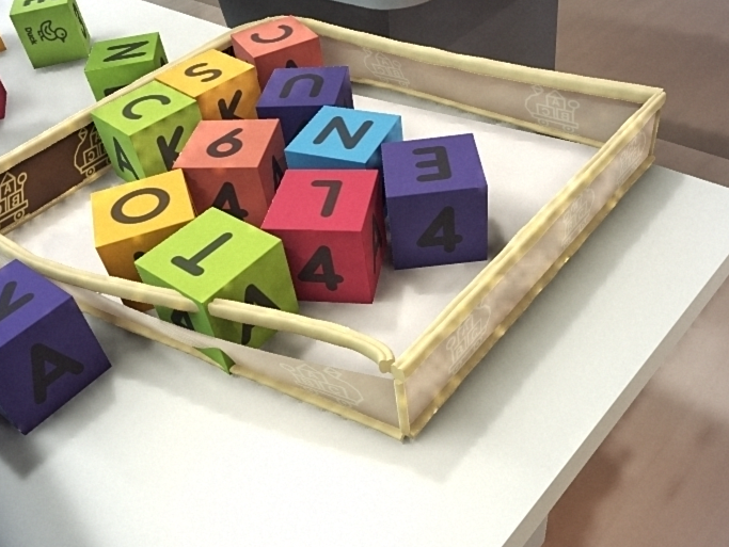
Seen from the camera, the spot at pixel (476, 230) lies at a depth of 35.1cm.
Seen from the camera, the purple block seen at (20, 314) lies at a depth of 30.3cm.
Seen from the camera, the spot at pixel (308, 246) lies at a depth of 33.1cm.
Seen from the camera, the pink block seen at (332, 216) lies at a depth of 32.8cm.
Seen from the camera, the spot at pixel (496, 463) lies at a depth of 27.8cm.
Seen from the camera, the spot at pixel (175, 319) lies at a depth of 33.0cm.
